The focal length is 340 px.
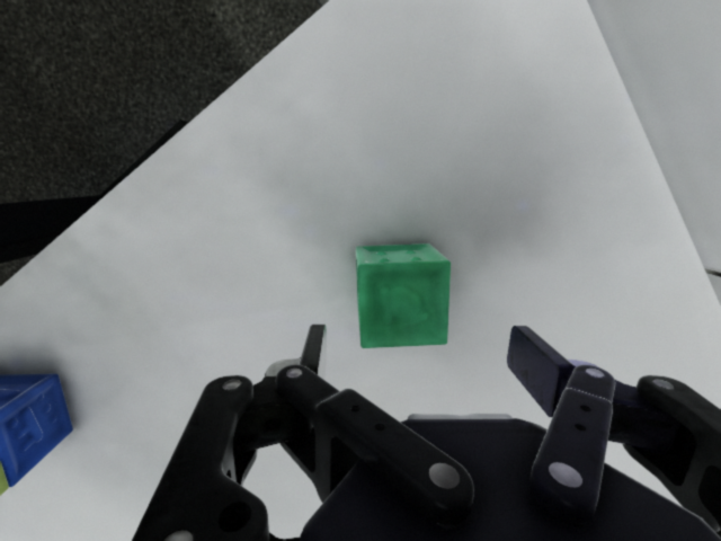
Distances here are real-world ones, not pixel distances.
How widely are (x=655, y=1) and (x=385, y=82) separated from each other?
147 mm

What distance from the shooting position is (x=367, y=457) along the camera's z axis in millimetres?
76

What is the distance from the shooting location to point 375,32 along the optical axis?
0.209m

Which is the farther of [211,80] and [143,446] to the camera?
[211,80]

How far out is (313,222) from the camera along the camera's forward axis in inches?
9.43

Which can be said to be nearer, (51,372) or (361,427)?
(361,427)

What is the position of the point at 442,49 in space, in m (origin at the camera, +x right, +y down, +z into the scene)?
(0.052, -0.140, 0.213)

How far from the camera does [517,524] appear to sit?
6.5cm

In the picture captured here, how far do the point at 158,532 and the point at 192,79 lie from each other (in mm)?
924

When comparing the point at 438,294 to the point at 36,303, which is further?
the point at 36,303

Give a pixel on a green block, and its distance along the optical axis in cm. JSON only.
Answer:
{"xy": [416, 313], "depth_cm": 20.4}

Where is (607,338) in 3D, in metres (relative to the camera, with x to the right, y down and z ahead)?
(0.202, 0.056, 0.276)

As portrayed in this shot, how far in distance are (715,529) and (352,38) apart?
0.260 meters

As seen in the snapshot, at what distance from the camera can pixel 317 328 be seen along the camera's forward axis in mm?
146

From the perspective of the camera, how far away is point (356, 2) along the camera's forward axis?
0.670 feet

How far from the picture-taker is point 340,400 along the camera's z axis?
0.090 m

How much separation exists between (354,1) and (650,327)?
0.325 meters

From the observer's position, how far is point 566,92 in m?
0.223
